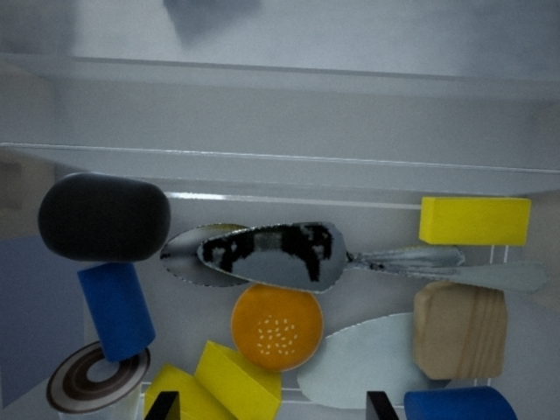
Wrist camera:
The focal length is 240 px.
- lens-to-toy bun seen at (297,324) distance: 0.15 m
- lens-to-yellow block seen at (472,220) distance: 0.15 m
- lens-to-cake server seen at (274,254) distance: 0.15 m
- lens-to-pixel (202,39) distance: 0.16 m
